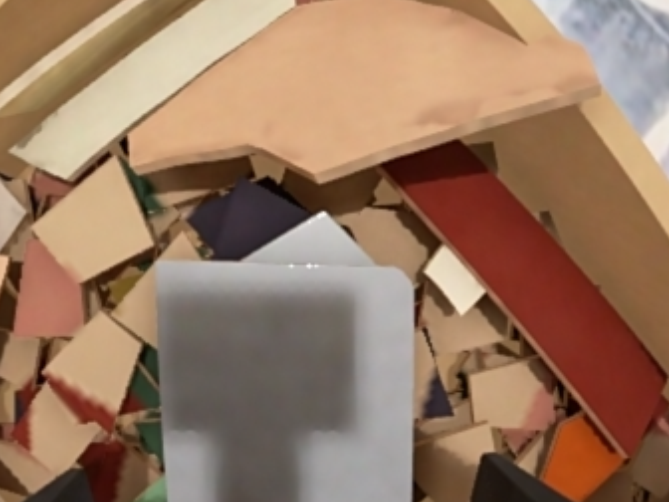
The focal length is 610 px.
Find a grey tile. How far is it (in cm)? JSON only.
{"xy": [263, 365], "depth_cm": 14.9}
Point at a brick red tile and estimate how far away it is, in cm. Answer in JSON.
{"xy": [630, 377], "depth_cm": 16.7}
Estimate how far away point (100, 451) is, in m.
0.18
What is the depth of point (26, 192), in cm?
16.9
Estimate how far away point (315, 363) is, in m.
0.15
